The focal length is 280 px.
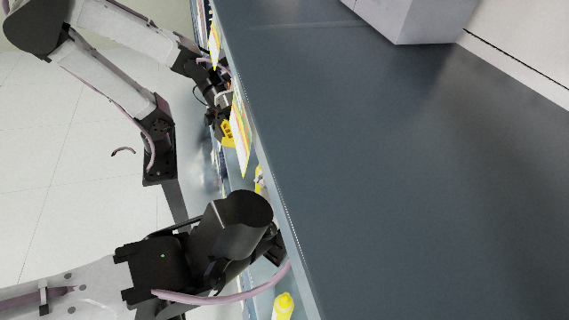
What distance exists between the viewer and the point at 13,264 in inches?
53.03

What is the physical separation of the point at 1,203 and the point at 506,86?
2.255m

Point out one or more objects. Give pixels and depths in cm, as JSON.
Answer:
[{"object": "price tag", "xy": [245, 125], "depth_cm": 28.9}]

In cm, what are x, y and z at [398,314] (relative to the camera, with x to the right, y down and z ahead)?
(6.5, 8.8, 15.9)

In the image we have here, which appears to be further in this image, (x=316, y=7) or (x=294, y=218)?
(x=316, y=7)

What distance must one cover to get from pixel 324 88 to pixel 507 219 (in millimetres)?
211

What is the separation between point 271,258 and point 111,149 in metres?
1.907

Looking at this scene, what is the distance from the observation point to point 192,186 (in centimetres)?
177.0

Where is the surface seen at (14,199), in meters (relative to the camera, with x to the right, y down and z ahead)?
(-1.536, 0.225, 1.585)

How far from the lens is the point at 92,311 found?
0.773 feet

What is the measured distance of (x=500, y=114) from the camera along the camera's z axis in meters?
0.321

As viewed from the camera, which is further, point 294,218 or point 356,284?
point 294,218

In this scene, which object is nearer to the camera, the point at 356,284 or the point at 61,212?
the point at 356,284

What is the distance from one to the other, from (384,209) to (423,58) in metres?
0.307

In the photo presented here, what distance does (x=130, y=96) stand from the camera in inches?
23.03

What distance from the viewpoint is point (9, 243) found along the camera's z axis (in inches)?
55.70

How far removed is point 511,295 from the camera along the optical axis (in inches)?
6.81

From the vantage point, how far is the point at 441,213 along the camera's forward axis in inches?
8.35
